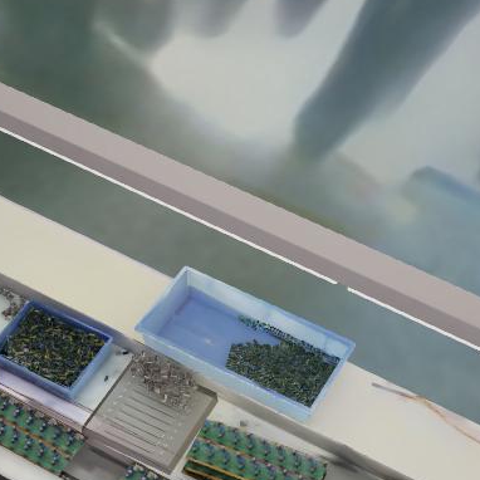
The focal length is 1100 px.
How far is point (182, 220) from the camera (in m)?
3.496
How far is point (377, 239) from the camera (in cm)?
352.1
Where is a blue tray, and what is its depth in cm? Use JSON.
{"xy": [201, 303], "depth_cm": 244.7}
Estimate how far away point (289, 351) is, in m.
2.382
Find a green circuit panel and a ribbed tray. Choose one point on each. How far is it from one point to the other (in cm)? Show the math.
Green circuit panel: pixel (27, 435), depth ≈ 206.4 cm
Ribbed tray: pixel (135, 425), depth ≈ 207.4 cm
Offset across the image ≈ 20.1 cm
Depth offset = 207.4 − 206.4 = 1.0 cm
Total distance = √(offset across the image² + depth offset²) = √(20.1² + 1.0²) = 20.1 cm
